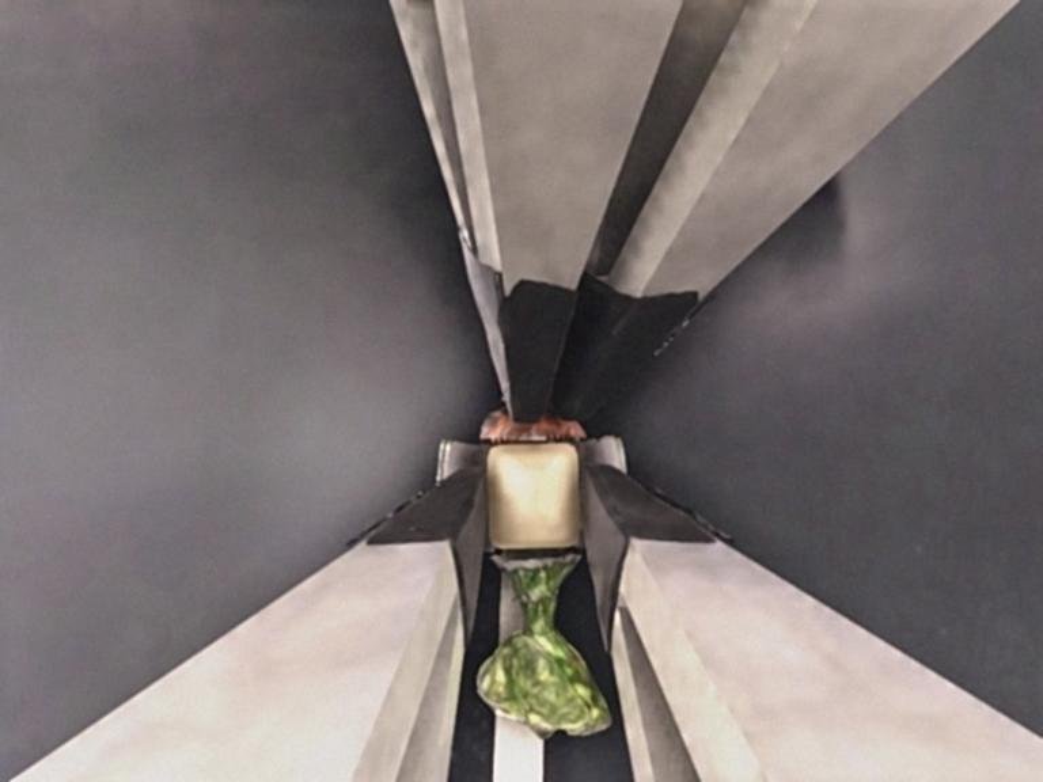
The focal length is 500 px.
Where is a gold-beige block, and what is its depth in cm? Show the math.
Pixel: (538, 493)
Opposite edges: (532, 443), (535, 546)
Span in pixels = sqrt((535 - 532)^2 + (546 - 443)^2) = 103 px
Physical span: about 1.7 cm
Distance from the camera = focal length * physical span / span in pixels = 500 * 1.7 / 103 = 8.3 cm
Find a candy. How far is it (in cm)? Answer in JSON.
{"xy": [569, 699], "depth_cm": 7.9}
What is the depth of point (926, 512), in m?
0.096
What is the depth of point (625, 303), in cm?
6.9
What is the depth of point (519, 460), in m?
0.083
